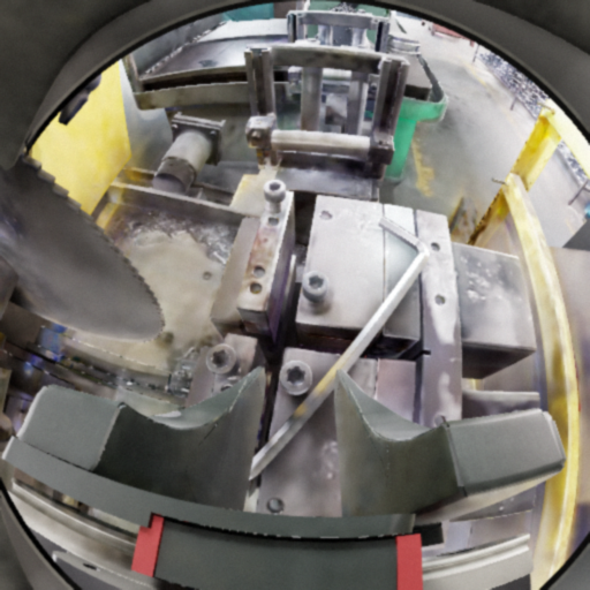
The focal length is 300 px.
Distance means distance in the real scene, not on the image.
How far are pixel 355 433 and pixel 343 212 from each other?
0.173m

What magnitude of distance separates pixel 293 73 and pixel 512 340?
0.746m

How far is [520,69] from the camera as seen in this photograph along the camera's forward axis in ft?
0.029

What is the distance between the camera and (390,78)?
1.152 feet

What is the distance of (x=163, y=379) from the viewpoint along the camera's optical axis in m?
0.485

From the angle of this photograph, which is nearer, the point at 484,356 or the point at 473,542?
the point at 484,356

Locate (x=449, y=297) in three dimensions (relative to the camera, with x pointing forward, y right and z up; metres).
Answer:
(0.186, 0.106, -0.002)

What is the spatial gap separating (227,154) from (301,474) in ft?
5.873

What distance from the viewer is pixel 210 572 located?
2.1cm

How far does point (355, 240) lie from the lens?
209mm

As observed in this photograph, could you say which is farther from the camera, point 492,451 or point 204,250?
point 204,250

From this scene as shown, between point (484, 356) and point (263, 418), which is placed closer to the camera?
point (484, 356)

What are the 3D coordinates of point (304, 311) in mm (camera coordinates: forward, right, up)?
(184, 6, -10)

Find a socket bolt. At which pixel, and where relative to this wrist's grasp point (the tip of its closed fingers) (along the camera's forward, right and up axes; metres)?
(289,378), offset (0.004, -0.005, -0.008)

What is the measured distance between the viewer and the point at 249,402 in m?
0.112

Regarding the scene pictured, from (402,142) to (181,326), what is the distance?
1410 mm

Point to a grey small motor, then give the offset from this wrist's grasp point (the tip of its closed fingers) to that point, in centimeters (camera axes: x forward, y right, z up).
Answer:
(198, 135), offset (63.6, -29.0, 51.1)

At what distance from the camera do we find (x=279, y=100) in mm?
1123

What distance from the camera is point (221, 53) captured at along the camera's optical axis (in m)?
1.217
